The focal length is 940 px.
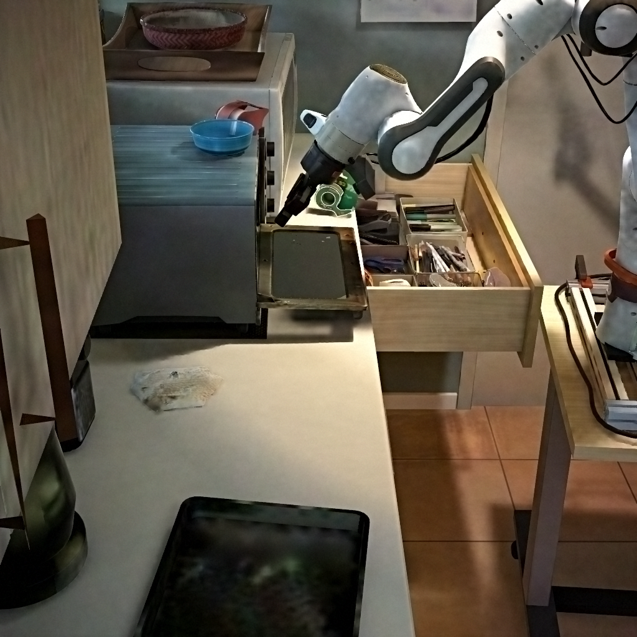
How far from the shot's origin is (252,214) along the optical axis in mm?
1539

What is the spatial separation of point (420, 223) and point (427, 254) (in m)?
0.214

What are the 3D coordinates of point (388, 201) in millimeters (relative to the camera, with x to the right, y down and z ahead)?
(194, -324, 2621)

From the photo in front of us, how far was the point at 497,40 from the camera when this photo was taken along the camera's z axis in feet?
5.168

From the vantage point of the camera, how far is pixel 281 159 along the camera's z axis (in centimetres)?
200.3

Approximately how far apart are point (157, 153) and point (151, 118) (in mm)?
267

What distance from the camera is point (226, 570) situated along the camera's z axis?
3.800 feet

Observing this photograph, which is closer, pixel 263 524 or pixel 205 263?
pixel 263 524

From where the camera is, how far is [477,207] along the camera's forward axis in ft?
8.172

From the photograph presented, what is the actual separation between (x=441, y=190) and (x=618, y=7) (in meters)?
1.188

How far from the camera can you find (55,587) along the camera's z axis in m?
1.114

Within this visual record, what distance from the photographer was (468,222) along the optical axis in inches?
102.99

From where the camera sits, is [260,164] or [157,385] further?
[260,164]

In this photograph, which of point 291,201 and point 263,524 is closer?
point 263,524

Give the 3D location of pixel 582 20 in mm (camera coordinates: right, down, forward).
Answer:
(428, -484, 1531)

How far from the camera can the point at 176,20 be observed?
2.308m

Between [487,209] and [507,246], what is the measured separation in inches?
8.83
